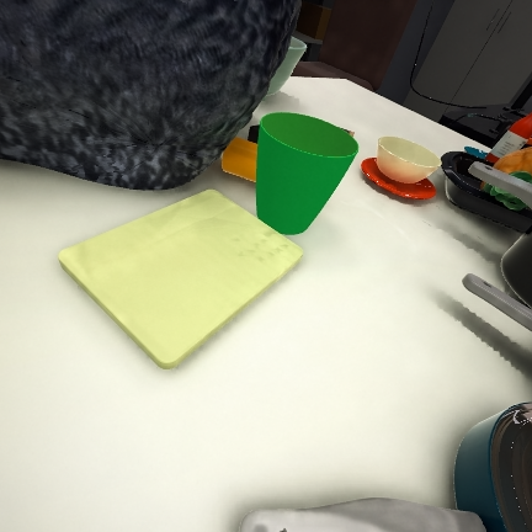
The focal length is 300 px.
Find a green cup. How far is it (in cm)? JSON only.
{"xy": [286, 202], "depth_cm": 22.8}
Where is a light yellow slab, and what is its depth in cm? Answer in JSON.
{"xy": [142, 264], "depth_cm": 19.2}
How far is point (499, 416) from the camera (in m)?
0.15
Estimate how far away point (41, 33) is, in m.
0.17
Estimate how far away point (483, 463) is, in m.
0.13
